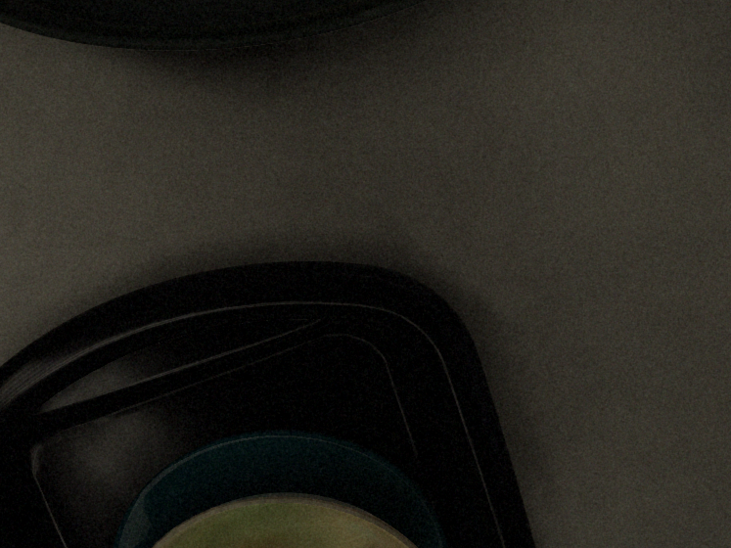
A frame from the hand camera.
> What distance separates the surface at x=39, y=86 from the surface at x=405, y=485? Tell me briefly.
About 6.3 inches.
> what is distance of the surface at x=39, y=86 to the camera
Tell me briefly.
Roughly 6.5 inches from the viewpoint.
> Could you tell me how far apart the surface at x=448, y=524 and the surface at x=572, y=538 really are? Tell me briefly.
Around 1.9 inches, point to point.
